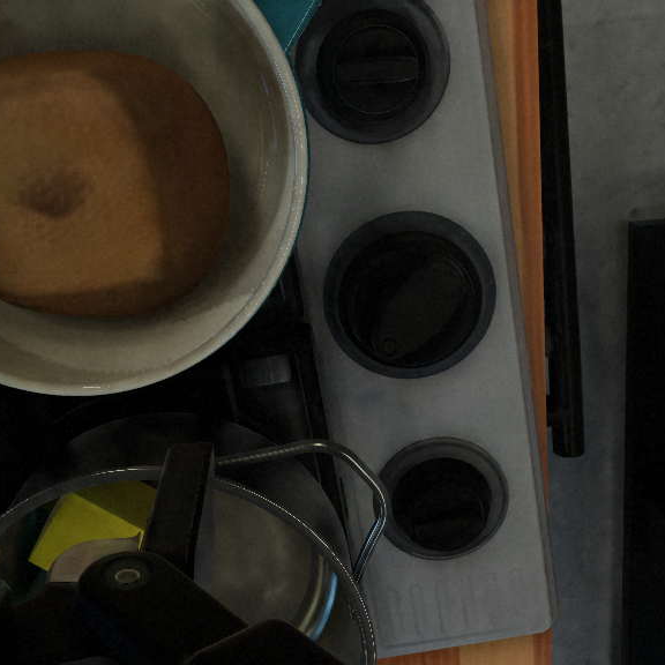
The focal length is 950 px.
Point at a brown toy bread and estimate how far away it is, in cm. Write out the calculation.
Position in the image: (109, 154)
Opposite edges: (79, 49), (79, 316)
Size in pixels = 316 - 49 = 267 px
Physical size ≈ 7.2 cm
Distance = focal length · physical size / size in pixels = 950 · 7.2 / 267 = 25.6 cm
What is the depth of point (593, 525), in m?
1.02
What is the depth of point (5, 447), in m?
0.35
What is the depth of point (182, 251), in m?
0.26
